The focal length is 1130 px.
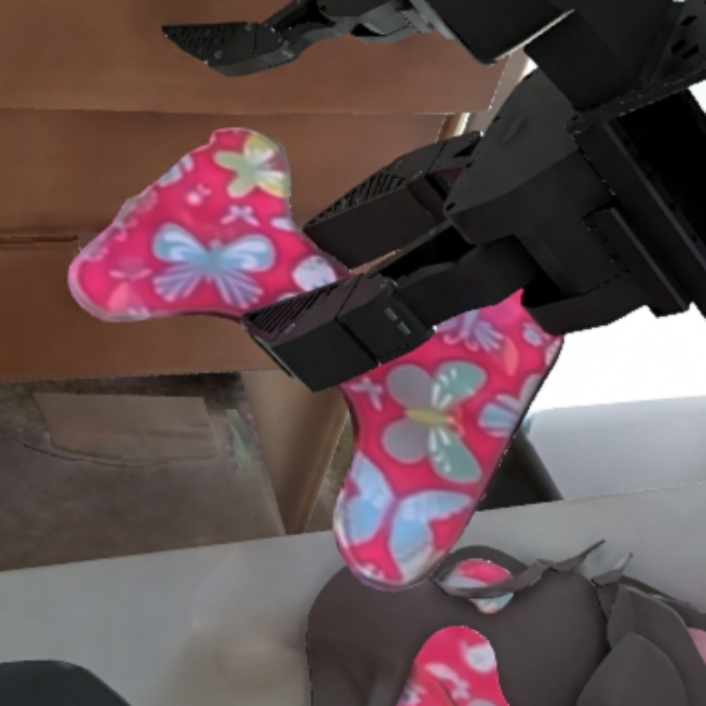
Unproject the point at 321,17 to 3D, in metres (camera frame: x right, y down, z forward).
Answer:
(-0.021, -0.216, 0.727)

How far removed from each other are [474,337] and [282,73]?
1.435 ft

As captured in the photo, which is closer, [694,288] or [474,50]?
[474,50]

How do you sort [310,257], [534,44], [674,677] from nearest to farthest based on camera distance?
[534,44] → [310,257] → [674,677]

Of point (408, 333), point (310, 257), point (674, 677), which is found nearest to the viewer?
point (408, 333)

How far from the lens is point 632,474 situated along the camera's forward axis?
1.186m

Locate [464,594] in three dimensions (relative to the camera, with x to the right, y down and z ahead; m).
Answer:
(0.056, 0.121, 0.568)

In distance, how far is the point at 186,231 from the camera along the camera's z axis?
0.471 metres

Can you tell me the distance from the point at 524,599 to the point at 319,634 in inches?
4.49

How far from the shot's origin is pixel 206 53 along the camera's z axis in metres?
0.750

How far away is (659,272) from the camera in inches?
12.83

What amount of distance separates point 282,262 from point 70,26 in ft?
1.304

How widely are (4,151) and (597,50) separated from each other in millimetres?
710

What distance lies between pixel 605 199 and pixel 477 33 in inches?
2.44

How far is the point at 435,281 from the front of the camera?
1.203 ft

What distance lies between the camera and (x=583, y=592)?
1.949ft

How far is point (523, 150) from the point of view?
33.7cm

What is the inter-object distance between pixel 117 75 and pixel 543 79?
51.9 cm

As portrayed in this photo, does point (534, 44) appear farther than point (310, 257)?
No

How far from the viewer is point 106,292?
0.442 metres

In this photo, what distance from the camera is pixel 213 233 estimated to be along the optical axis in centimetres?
47.6

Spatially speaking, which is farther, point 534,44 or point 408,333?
point 408,333

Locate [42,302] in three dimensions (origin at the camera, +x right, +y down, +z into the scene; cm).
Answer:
(-28.1, -4.5, 101.9)
